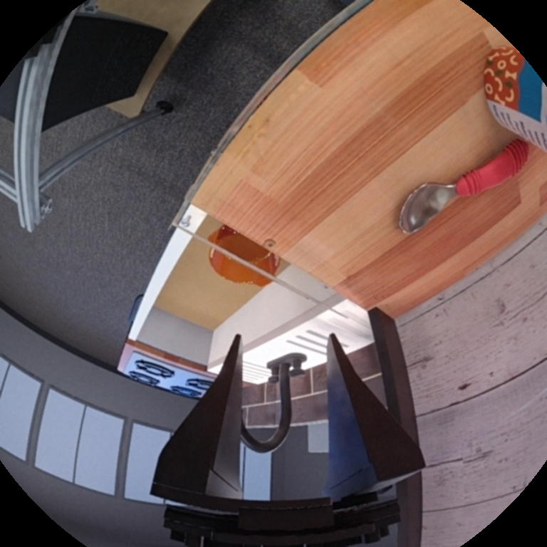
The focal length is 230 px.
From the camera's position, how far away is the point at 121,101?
12.47 inches

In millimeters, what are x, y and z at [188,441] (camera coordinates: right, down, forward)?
(-30, 60, 62)

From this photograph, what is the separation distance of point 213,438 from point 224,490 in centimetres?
3.6

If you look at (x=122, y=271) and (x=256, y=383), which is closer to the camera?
(x=256, y=383)

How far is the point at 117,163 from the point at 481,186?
0.879m

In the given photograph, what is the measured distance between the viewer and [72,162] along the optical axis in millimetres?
210

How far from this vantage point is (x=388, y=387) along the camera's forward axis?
0.566 feet

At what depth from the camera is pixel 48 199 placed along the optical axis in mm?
158

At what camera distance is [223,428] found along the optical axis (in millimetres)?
72

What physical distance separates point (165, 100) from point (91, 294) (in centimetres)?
131.8

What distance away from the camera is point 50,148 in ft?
1.560

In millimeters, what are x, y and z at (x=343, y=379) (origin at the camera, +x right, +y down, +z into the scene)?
(30, 46, 88)

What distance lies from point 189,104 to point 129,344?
1.982 feet

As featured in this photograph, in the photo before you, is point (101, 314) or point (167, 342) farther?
point (101, 314)

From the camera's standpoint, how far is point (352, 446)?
7.0 cm

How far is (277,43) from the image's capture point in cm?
35.5

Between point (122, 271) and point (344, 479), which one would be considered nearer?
point (344, 479)
